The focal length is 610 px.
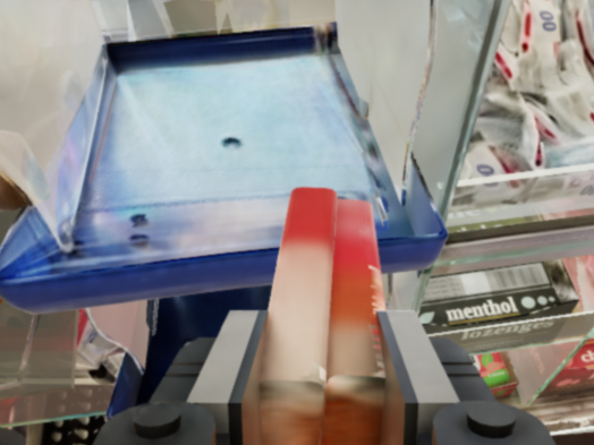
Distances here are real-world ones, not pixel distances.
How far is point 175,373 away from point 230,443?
0.020 metres

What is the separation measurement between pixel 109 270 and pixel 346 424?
0.424 feet

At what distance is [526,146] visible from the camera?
26.6cm

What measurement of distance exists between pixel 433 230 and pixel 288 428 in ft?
0.470

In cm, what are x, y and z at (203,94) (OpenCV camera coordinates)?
(-5.5, -7.5, 37.0)

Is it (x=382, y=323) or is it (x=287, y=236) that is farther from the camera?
(x=287, y=236)

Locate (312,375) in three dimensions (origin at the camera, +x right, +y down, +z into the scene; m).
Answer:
(0.002, 0.023, 0.090)

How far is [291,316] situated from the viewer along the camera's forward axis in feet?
0.336

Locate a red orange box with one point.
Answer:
(363,366)

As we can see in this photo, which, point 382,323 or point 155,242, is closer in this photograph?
point 382,323

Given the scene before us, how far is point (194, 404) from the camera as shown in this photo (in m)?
0.069

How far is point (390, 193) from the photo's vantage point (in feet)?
0.912

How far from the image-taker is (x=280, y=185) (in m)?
0.286

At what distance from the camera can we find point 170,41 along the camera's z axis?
0.386 m

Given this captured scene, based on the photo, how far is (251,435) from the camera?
80mm

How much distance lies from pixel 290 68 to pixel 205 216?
15.4 centimetres

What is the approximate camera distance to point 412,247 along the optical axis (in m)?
0.214
